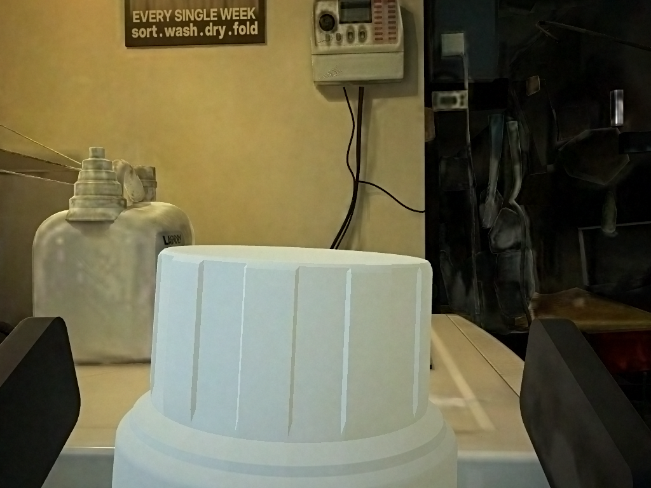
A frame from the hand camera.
**Question:** Need depth of the spot at pixel [138, 89] from the camera.
**Answer:** Approximately 4.0 ft

**Question:** Need depth of the spot at pixel [46, 107] from the camera.
**Answer:** Approximately 4.0 ft

**Question:** Need depth of the spot at pixel [54, 117] from the camera.
**Answer:** Approximately 4.0 ft

**Question:** Need depth of the spot at pixel [470, 455] from the camera.
**Answer:** Approximately 1.4 ft

**Question:** Need depth of the spot at pixel [554, 142] from the camera.
**Answer:** Approximately 6.0 ft

**Question:** Need depth of the spot at pixel [253, 125] from the camera.
**Answer:** Approximately 4.0 ft

**Question:** Compute the norm of the vector from the spot at pixel [54, 117] to the spot at pixel [470, 455].
**Answer:** Approximately 3.7 ft

